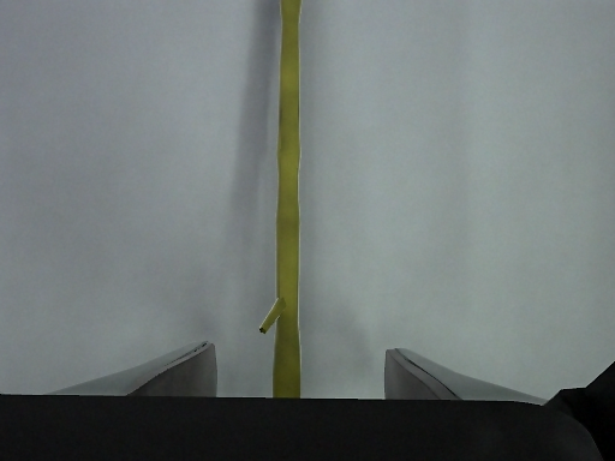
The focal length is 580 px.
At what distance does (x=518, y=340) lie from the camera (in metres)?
0.155

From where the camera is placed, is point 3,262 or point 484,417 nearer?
point 484,417

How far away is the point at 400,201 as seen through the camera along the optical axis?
157mm

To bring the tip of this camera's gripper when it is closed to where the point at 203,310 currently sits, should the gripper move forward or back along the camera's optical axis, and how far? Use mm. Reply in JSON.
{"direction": "forward", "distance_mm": 19}

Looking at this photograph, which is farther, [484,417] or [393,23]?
[393,23]

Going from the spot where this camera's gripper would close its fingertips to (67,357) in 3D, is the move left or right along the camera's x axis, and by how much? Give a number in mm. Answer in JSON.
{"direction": "left", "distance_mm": 62}

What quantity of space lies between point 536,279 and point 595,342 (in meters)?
0.023

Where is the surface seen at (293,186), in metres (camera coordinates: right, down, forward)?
(-0.003, -0.011, 0.141)

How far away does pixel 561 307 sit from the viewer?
15.5 cm

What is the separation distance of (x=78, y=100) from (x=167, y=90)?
25mm

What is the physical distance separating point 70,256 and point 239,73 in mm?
67

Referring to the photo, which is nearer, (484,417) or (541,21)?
(484,417)

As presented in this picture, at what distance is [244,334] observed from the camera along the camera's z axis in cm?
15.5

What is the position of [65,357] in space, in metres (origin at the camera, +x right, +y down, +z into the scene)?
(-0.064, 0.034, 0.155)

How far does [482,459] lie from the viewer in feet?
0.068

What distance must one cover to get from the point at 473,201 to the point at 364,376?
5.5 centimetres

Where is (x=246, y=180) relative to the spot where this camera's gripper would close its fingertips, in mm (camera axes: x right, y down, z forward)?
(-14, -40, 21)

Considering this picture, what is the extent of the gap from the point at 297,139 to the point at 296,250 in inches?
1.09

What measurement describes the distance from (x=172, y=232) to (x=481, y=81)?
9.3 centimetres

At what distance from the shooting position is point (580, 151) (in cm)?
15.8

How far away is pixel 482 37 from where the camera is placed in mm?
160

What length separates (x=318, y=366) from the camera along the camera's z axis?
0.154 metres

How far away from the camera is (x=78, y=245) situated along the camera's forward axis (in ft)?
0.516

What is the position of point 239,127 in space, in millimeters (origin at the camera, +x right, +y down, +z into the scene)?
(-18, -28, 159)

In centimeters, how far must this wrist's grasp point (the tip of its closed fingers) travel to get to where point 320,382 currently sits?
2.3
